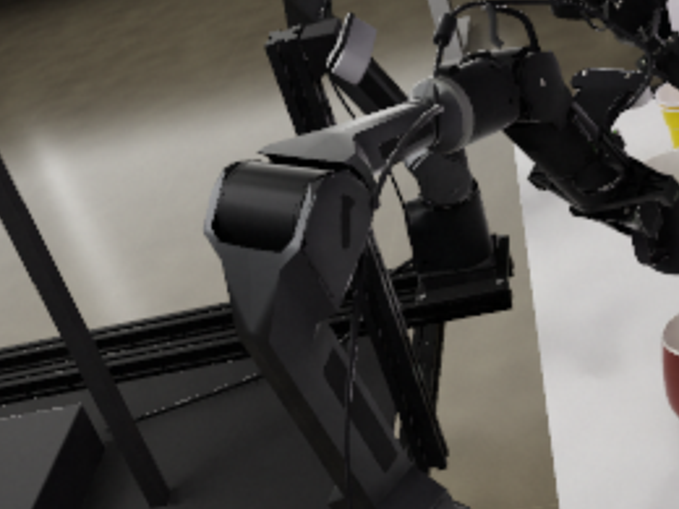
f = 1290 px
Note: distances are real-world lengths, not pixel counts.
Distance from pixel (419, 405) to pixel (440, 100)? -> Around 1.4 feet.
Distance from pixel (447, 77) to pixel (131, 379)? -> Around 2.8 feet.
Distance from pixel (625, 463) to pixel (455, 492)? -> Around 4.3 feet.
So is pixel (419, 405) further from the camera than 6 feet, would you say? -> no
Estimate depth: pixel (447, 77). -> I'd estimate 3.1 feet.
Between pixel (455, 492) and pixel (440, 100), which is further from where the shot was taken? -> Pixel (455, 492) is the more distant one.
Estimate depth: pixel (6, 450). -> About 4.8 feet from the camera.
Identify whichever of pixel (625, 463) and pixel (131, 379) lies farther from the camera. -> I'd go with pixel (131, 379).
